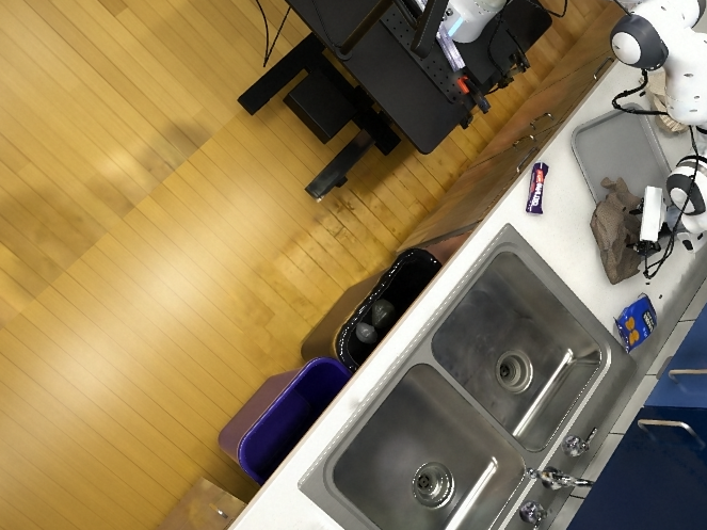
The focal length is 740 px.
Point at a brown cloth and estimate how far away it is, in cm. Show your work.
Location: (620, 230)
Opposite edges: (614, 182), (616, 283)
Size in the image = sqrt((616 - 614)**2 + (283 - 182)**2) = 101 px
Actual size ~ 28.0 cm
Depth = focal length * actual size / size in the image = 740 * 28.0 / 101 = 205.1 cm
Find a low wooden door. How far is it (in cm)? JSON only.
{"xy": [451, 223], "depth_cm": 229.1}
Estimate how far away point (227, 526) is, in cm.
169.0
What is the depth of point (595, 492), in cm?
120.6
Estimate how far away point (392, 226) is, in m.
2.703
